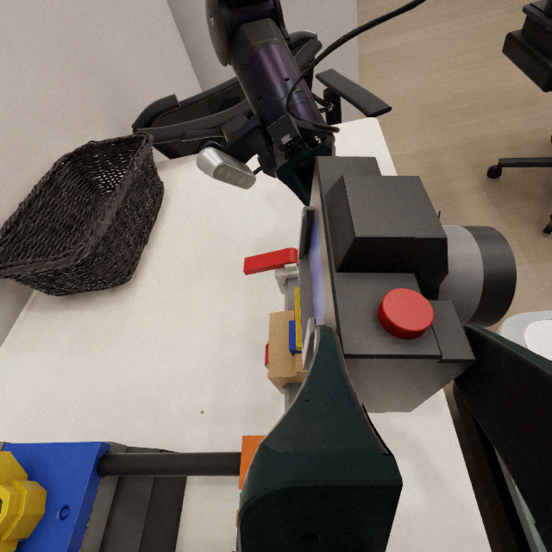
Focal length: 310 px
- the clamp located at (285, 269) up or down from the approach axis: down
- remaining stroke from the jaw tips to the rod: 5.2cm
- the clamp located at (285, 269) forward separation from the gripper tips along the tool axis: 14.7cm
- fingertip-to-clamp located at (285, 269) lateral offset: 3.5cm left
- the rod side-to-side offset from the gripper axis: 11.9cm left
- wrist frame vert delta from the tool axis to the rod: 14.4cm down
